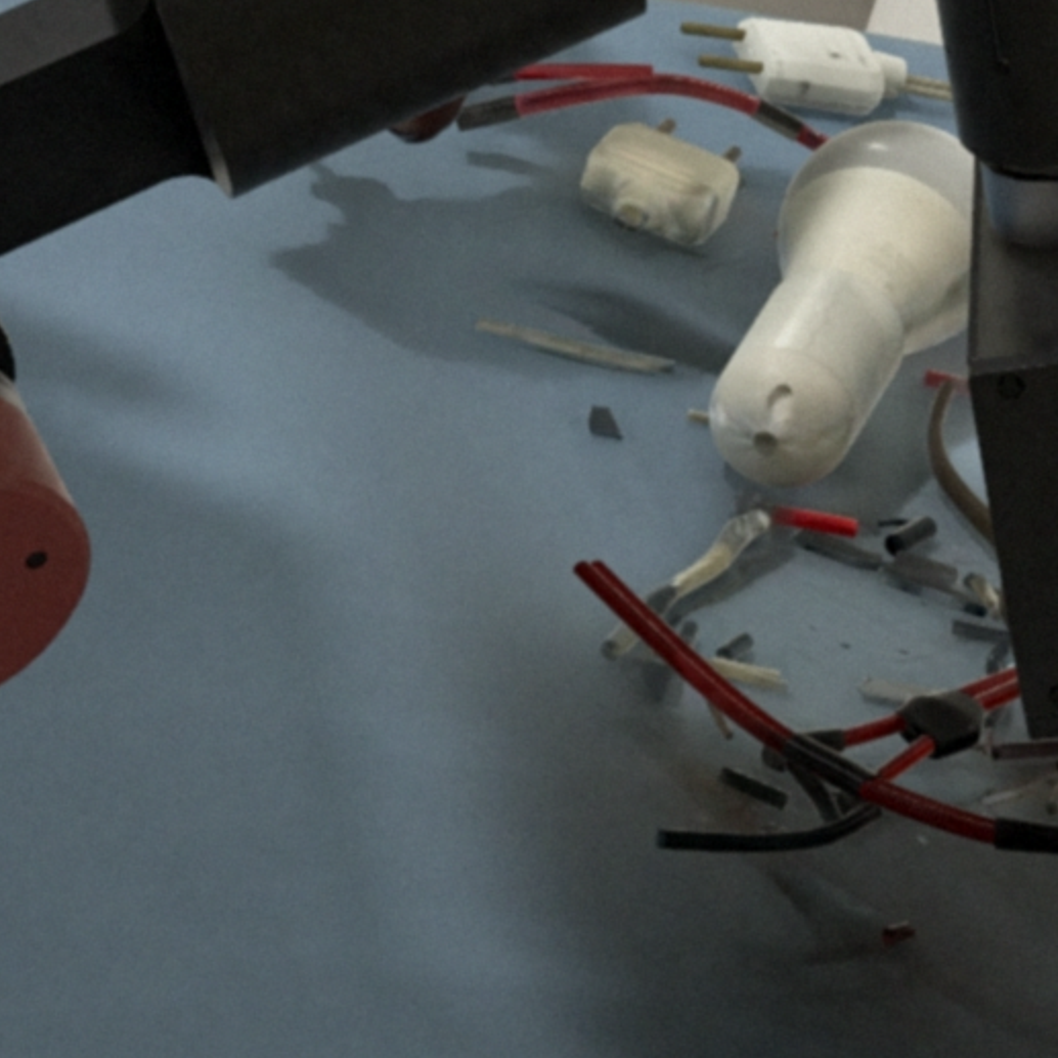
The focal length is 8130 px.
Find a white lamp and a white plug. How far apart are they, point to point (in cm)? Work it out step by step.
White lamp: at (819, 348), depth: about 197.5 cm
White plug: at (786, 50), depth: about 217.7 cm
Offset across the image: about 8.4 cm
Depth offset = 217.7 - 197.5 = 20.2 cm
Distance = sqrt(offset across the image^2 + depth offset^2) = sqrt(8.4^2 + 20.2^2) = 21.9 cm
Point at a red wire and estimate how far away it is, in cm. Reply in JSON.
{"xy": [1003, 831], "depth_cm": 177.8}
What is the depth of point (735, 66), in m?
2.17
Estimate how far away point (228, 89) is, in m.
1.56
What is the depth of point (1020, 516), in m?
1.66
